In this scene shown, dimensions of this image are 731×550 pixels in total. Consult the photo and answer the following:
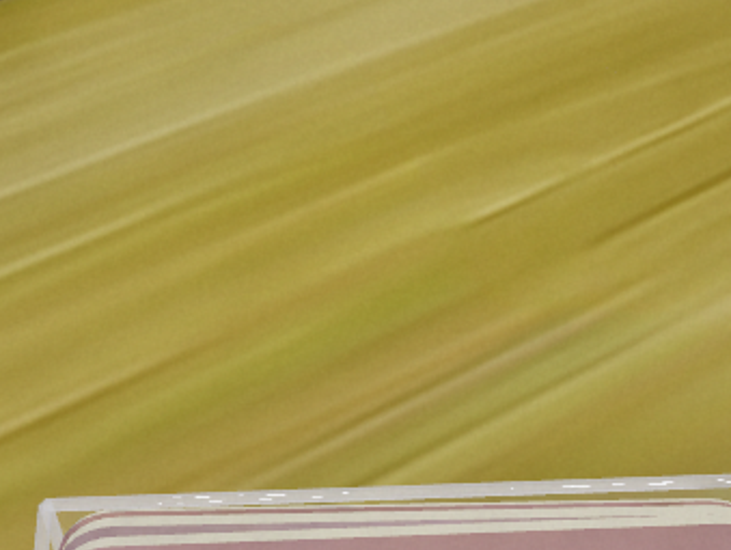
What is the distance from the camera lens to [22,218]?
285 mm

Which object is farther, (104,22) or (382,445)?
(104,22)

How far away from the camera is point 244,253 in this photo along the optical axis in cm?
27.1

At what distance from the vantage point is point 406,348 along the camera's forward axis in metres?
0.25

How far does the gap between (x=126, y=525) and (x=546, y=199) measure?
195mm

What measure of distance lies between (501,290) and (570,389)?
3.5 centimetres

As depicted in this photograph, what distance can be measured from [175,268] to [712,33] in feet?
0.63

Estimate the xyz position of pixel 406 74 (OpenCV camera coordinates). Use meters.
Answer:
(0.013, -0.065, 0.312)

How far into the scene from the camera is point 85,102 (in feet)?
1.03

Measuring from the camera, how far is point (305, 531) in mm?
102

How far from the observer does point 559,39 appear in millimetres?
318

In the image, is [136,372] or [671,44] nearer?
[136,372]

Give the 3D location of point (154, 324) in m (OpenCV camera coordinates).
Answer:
(-0.056, 0.013, 0.259)

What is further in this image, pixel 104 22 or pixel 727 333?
pixel 104 22

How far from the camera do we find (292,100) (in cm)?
30.8

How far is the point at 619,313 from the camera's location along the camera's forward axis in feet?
0.82

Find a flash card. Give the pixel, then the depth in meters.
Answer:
[371,518], 0.103 meters

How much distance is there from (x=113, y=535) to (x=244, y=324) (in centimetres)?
15.3
